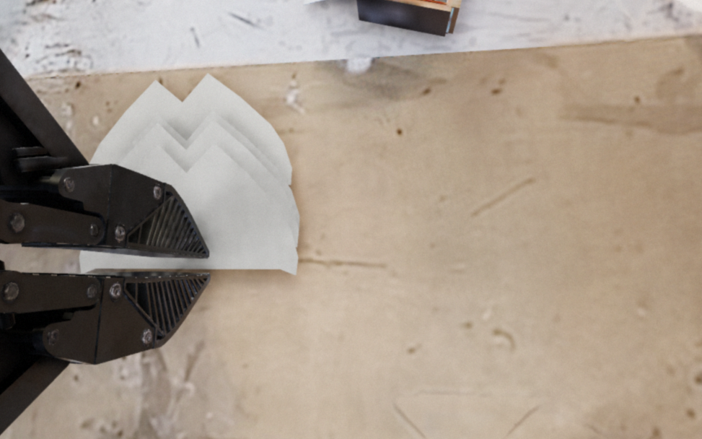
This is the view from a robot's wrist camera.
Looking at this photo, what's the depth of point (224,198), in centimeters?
It's about 20.2 cm away.
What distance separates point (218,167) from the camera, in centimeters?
It's 20.2 cm away.
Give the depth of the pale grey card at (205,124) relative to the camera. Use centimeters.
Depth: 20.7 cm.
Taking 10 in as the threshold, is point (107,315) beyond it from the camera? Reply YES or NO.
NO.
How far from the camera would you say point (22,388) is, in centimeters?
Its depth is about 10.3 cm.
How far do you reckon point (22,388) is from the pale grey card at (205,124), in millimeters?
134 mm or so.
